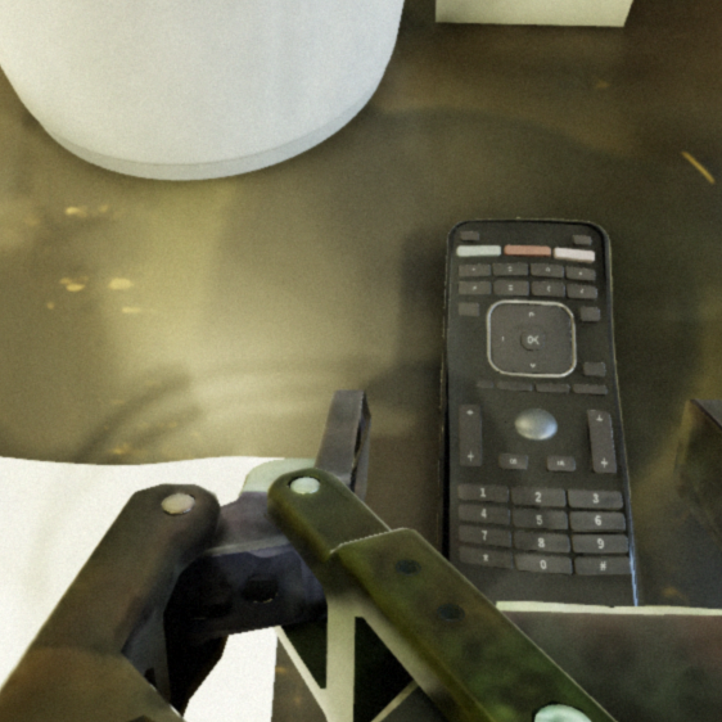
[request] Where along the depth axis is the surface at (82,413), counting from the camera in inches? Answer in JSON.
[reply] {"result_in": 9.9}
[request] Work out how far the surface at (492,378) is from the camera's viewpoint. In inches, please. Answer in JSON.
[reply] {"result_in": 9.1}
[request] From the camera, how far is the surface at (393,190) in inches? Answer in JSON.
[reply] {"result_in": 11.5}
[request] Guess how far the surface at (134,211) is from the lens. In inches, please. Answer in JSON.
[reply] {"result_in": 11.4}
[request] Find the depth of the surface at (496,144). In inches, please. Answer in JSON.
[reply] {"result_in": 11.9}
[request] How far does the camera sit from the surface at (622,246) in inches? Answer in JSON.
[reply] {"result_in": 10.9}
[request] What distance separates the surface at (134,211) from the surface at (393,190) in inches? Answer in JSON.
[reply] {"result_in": 3.8}
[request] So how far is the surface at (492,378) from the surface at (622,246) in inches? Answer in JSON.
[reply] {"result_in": 3.4}
